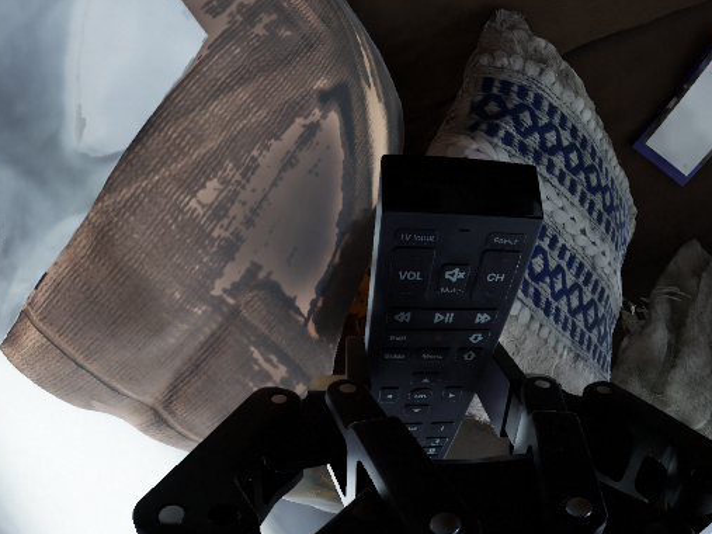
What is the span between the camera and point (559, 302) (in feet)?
1.506

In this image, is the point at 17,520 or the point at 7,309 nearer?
the point at 7,309

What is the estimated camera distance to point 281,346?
1.138 ft

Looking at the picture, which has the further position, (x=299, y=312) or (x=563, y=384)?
(x=563, y=384)

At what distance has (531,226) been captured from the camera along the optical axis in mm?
113

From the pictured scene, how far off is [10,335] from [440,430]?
0.318 meters

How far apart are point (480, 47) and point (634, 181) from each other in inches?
15.28

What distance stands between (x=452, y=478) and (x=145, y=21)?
0.279m

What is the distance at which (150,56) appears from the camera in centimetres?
23.2

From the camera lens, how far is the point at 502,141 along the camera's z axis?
1.385ft

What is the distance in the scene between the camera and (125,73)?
0.227 meters

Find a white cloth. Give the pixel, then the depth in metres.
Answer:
(31, 73), 0.193 metres

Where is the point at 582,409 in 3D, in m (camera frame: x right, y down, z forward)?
(0.066, 0.041, 0.115)

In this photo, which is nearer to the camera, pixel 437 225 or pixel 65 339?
pixel 437 225

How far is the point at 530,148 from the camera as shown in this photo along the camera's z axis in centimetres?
43.5

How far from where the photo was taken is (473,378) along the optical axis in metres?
0.157

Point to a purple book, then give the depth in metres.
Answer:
[681, 180], 0.605 metres

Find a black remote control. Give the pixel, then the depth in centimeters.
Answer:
[461,266], 12.1 centimeters

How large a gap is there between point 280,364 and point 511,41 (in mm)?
410

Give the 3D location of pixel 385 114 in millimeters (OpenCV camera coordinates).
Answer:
(29, -149, 422)
